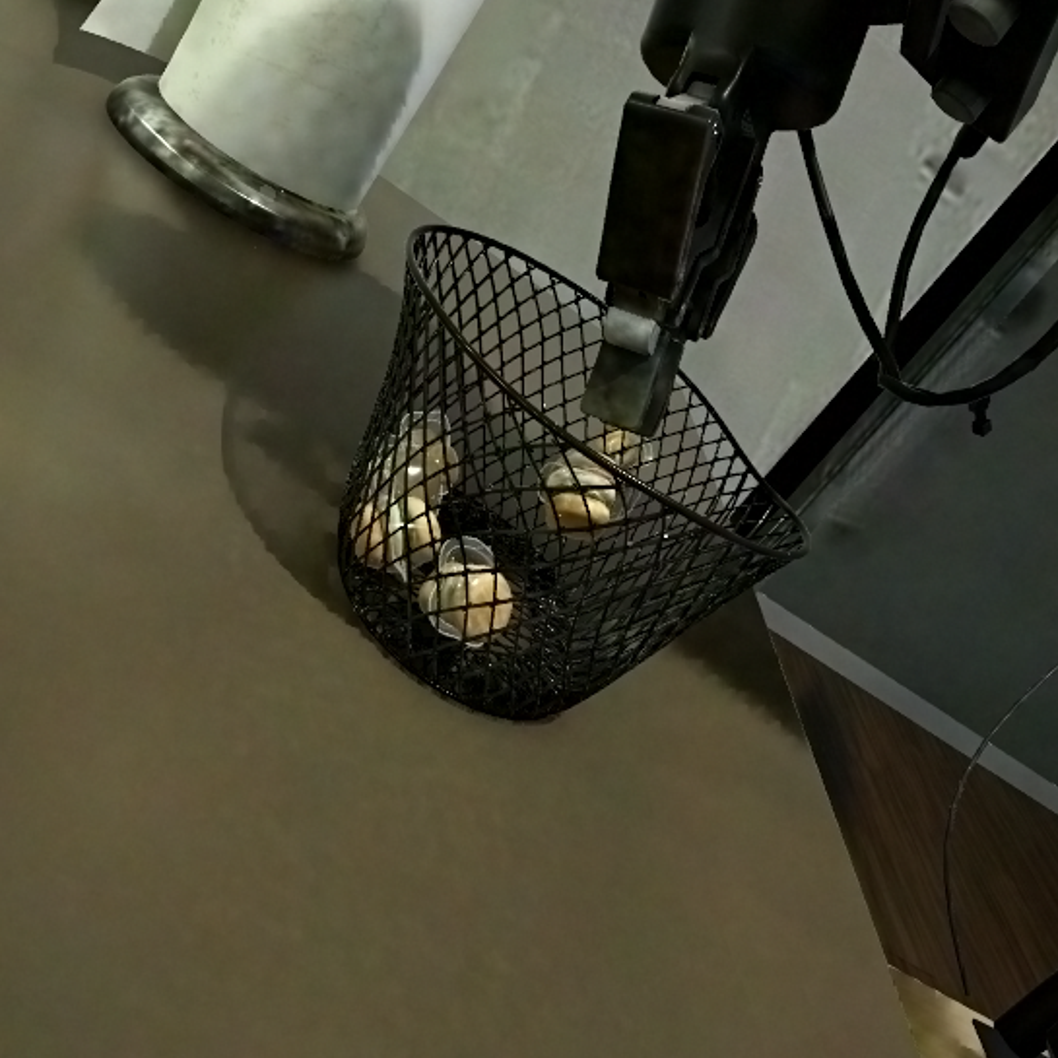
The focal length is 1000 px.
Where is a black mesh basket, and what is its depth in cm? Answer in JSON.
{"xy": [385, 408], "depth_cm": 35.4}
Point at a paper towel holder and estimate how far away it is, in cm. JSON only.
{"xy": [294, 214], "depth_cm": 59.6}
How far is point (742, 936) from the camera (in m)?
0.344
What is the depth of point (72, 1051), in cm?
18.7
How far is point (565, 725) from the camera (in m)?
0.379
